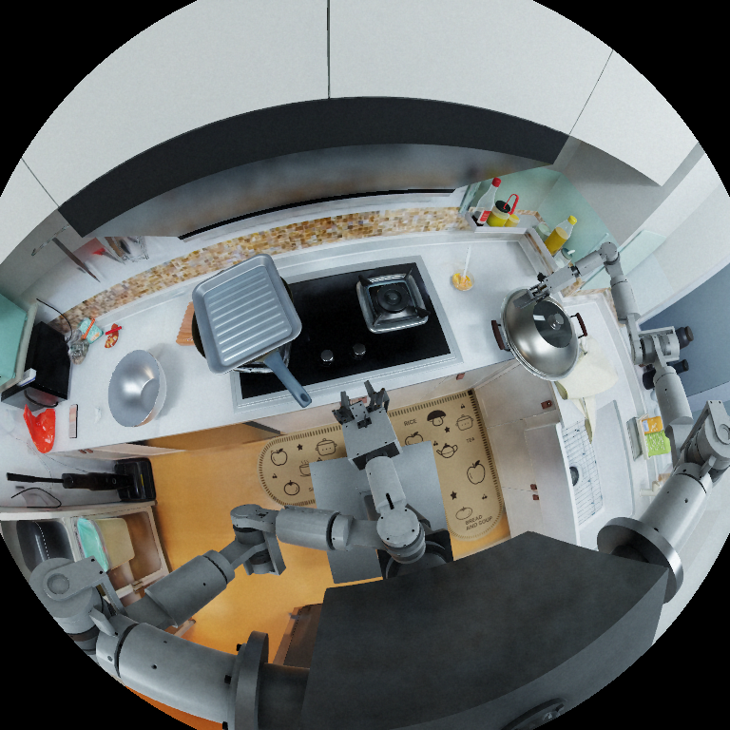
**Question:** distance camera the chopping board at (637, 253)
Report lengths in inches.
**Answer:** 26.3

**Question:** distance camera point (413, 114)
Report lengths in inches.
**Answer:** 10.8

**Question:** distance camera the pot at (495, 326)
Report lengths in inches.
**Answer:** 33.8

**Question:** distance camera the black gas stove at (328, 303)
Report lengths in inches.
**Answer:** 38.8

